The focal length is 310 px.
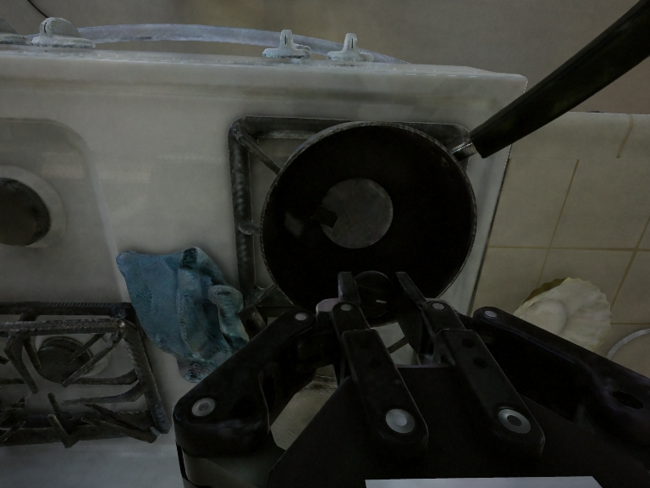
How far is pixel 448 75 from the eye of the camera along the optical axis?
0.309m

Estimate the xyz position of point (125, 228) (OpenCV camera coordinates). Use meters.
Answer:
(-0.239, -0.019, 0.368)

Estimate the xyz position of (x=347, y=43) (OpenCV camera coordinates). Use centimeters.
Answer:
(2.5, -22.2, 34.1)

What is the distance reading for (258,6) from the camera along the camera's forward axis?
3.401ft

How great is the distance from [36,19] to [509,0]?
5.257 feet

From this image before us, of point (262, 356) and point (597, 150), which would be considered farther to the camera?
point (597, 150)

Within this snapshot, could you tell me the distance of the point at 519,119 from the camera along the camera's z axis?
0.213 metres

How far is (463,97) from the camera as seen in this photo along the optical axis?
0.317 m

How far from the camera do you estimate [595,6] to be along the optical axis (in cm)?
105.9

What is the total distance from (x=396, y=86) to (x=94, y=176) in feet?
1.173

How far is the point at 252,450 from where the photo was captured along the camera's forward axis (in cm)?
7.2

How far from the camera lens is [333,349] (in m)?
0.119

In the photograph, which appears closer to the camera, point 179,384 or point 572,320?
point 572,320

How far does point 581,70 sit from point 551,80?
0.015 m

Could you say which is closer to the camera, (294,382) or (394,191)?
(294,382)

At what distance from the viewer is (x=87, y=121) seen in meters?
0.322

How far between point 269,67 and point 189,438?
12.57 inches
